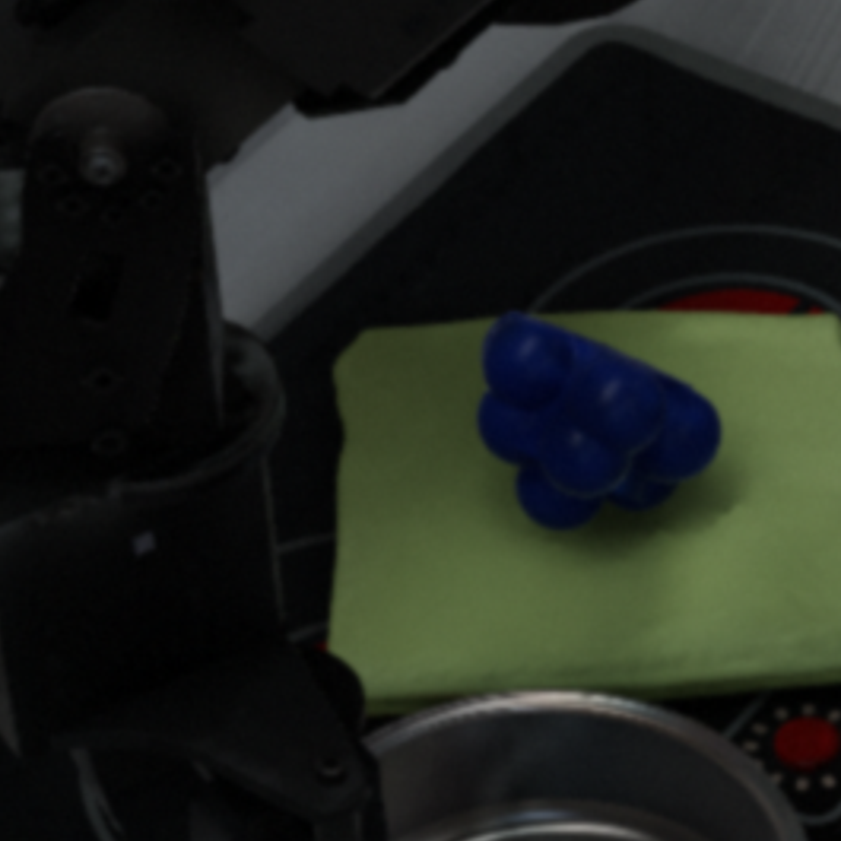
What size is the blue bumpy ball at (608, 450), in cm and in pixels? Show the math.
Real span ≈ 4.0 cm
Endpoints: (482, 393), (679, 483)
Span in the image = √((679 − 482)² + (483 − 393)²) = 217 px
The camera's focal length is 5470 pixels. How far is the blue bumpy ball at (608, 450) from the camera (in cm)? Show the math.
Depth = focal length × real span / span in the image = 5470 × 4.0 / 217 = 100.8 cm
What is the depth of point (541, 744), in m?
0.97
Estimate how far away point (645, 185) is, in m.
1.11
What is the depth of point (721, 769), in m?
0.95
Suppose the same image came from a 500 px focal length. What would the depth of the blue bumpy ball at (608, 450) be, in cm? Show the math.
Depth = focal length × real span / span in the image = 500 × 4.0 / 217 = 9.2 cm
